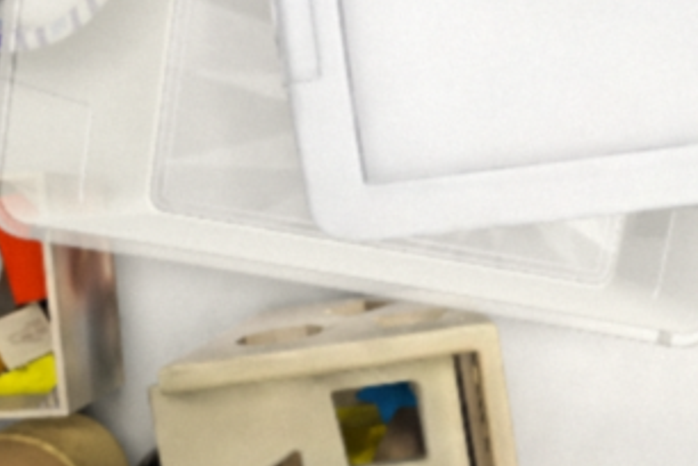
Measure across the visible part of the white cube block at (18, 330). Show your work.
True size ≈ 3.0 cm
Edges: (10, 313), (32, 360)
Size in the image = sqrt((32 - 10)^2 + (360 - 313)^2) = 52 px
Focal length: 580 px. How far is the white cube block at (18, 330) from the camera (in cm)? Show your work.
Depth = focal length * true size / size in the image = 580 * 3.0 / 52 = 33.5 cm
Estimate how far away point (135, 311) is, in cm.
37.2
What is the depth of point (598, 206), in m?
0.24
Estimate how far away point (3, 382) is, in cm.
34.3
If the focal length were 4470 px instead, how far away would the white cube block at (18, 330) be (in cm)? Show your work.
Depth = focal length * true size / size in the image = 4470 * 3.0 / 52 = 257.9 cm
